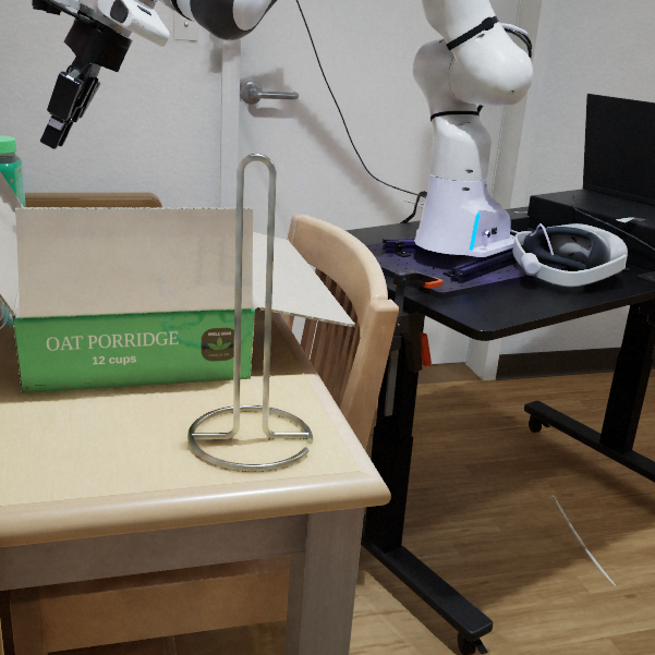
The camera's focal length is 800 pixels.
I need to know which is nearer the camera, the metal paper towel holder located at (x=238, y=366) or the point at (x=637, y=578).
the metal paper towel holder located at (x=238, y=366)
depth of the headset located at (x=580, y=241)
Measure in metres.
Roughly 1.61 m from the viewpoint.
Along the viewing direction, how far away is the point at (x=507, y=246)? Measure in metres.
The camera is 1.60 m from the point at (x=507, y=246).
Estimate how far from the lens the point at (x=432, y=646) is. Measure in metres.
Approximately 1.66 m.
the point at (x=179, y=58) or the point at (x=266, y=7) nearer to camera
The point at (x=266, y=7) is in front.
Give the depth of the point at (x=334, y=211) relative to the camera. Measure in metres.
2.62 m or so.
